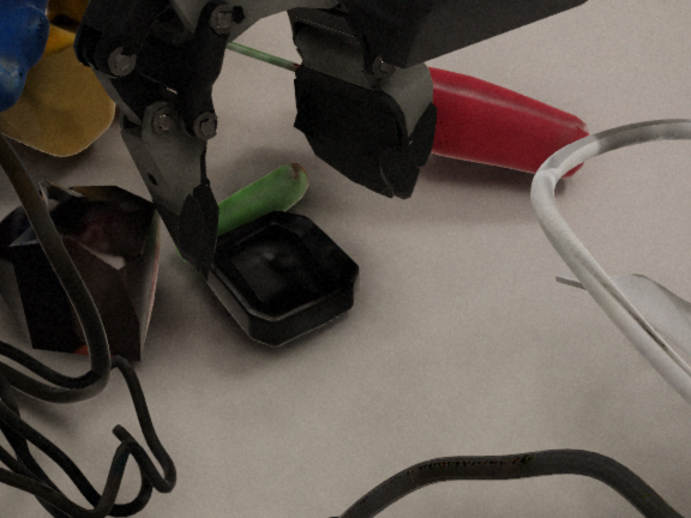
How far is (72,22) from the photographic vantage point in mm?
580

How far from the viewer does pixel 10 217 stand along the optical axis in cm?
53.0

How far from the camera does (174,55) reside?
18.57 inches

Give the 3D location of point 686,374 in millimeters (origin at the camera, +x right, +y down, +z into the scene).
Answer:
(72, 24, 338)

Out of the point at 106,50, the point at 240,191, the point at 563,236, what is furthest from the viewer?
the point at 240,191

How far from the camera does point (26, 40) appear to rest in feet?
1.749

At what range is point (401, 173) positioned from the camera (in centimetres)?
51.0

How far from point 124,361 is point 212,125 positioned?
0.244 ft

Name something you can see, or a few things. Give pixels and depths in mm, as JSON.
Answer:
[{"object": "black open casing", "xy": [299, 275], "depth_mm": 537}]

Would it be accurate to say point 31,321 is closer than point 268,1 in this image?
No

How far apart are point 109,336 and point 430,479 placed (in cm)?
18.2

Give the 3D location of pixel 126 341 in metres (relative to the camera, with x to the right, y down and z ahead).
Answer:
(-0.070, 0.026, 0.513)

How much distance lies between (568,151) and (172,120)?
0.126 metres

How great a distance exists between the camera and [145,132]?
0.478 meters

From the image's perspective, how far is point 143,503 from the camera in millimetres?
438

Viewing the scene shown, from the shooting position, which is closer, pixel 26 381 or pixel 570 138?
pixel 26 381

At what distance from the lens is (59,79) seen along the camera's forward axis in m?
0.563

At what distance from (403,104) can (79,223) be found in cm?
10.7
